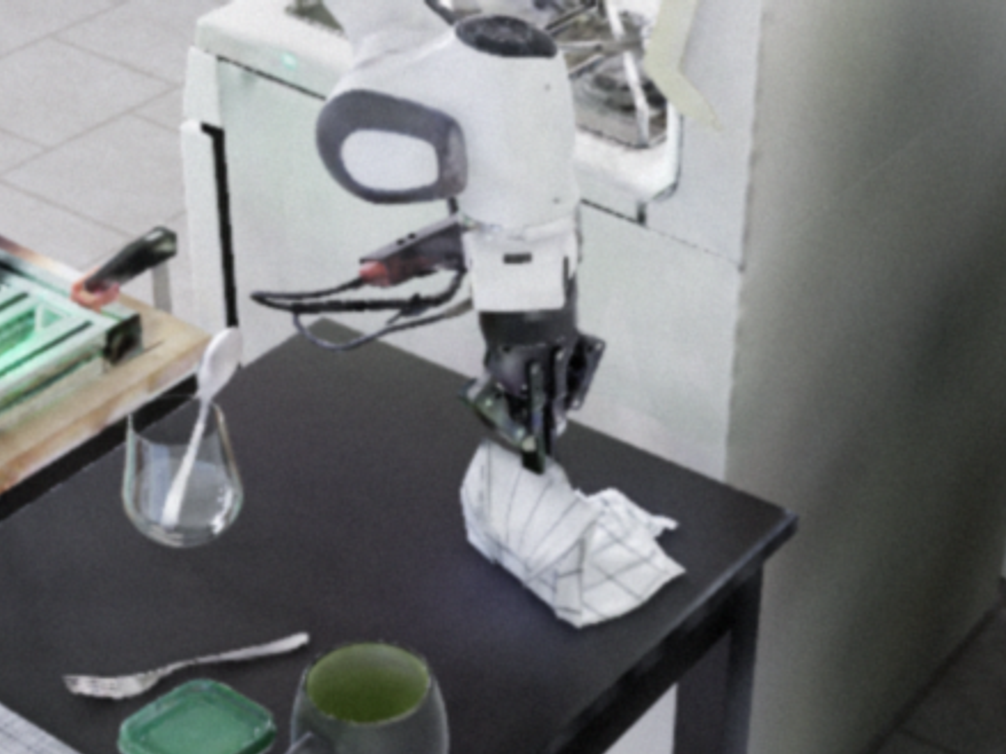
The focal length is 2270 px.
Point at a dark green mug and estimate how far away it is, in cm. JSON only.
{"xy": [363, 750], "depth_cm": 151.7}
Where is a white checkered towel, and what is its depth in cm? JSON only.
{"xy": [576, 574], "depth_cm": 174.8}
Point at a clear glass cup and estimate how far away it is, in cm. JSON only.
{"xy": [195, 480], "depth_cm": 175.3}
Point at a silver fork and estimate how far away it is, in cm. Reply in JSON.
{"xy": [134, 684], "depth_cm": 167.5}
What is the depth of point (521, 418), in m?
1.731
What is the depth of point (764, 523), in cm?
190.8
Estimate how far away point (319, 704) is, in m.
1.593
